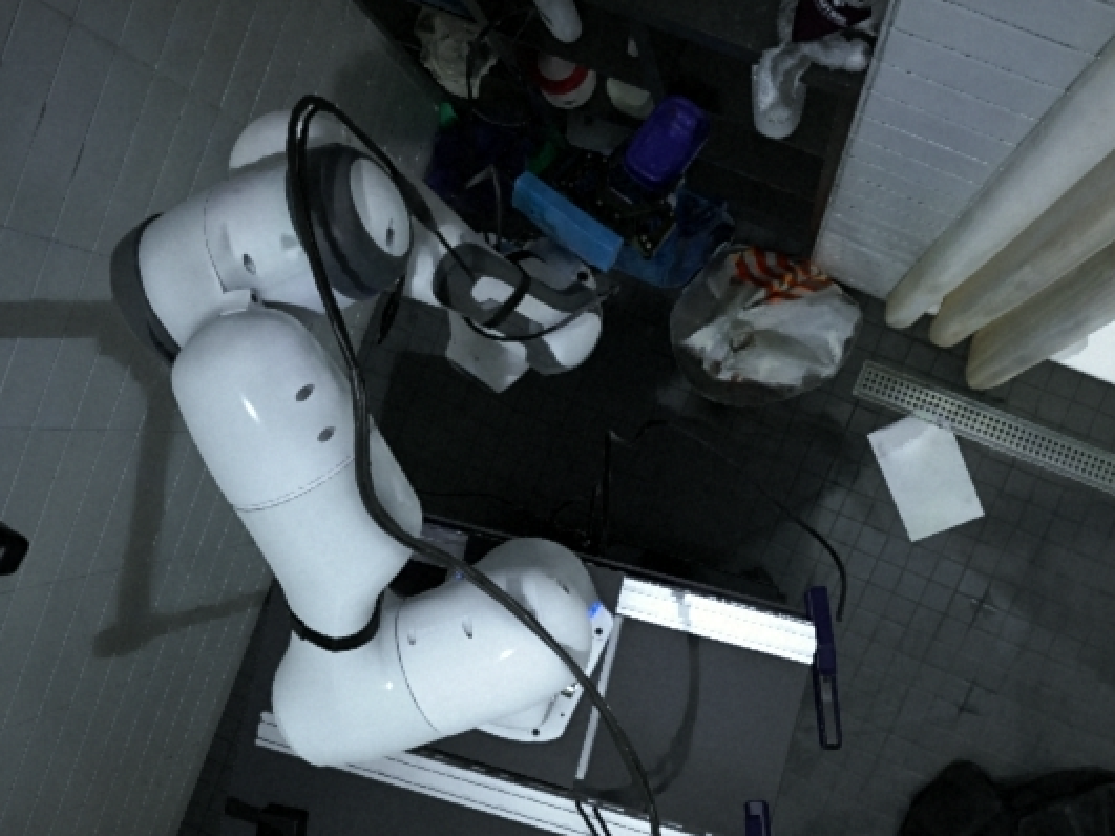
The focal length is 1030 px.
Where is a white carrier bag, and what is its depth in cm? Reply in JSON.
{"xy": [733, 341], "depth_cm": 186.5}
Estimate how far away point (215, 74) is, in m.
1.336
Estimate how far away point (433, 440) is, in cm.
210.0
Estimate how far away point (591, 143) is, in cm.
183.8
